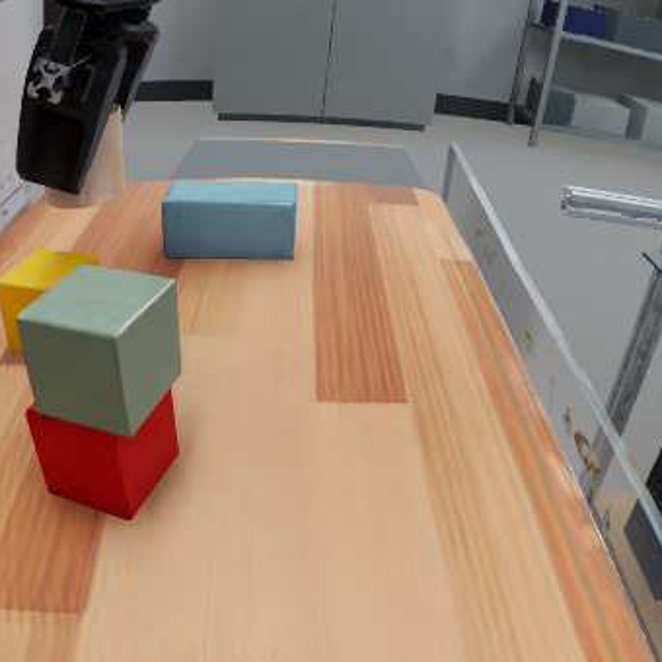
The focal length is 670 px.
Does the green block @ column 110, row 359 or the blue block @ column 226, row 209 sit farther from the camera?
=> blue block
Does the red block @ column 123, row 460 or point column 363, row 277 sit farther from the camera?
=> point column 363, row 277
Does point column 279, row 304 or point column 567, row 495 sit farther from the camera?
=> point column 279, row 304
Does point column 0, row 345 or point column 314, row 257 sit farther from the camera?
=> point column 314, row 257
